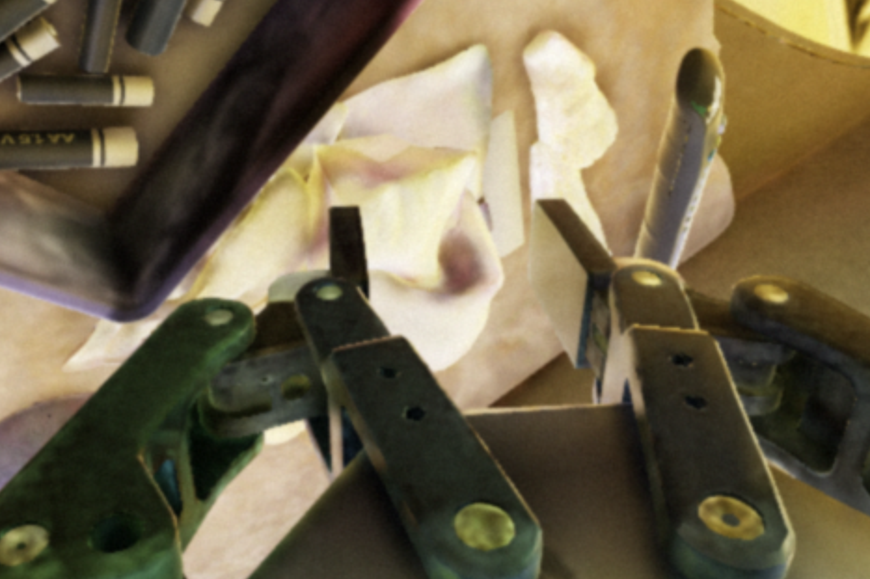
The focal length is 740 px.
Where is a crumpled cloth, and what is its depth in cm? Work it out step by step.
Pixel: (584, 125)
Opposite edges: (531, 144), (614, 140)
Size in the image = √((614 − 531)² + (144 − 140)²) = 83 px
Physical size ≈ 4.5 cm
Depth = focal length × physical size ÷ size in the image = 740 × 4.5 ÷ 83 = 40.1 cm
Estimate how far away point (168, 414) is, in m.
0.10
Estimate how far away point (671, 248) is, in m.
0.41
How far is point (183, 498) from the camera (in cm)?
10.6
